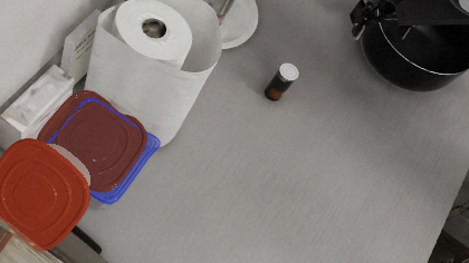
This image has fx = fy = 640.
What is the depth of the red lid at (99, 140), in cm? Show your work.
Actual span ≈ 17.2 cm
Endpoints: (61, 104), (130, 170)
Span in pixels = √((130 − 61)² + (170 − 104)²) = 95 px
Distance from the camera = focal length × actual span ÷ span in pixels = 640 × 17.2 ÷ 95 = 115.9 cm
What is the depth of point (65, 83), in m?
1.12
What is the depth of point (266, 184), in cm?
124.4
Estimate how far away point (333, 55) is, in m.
1.44
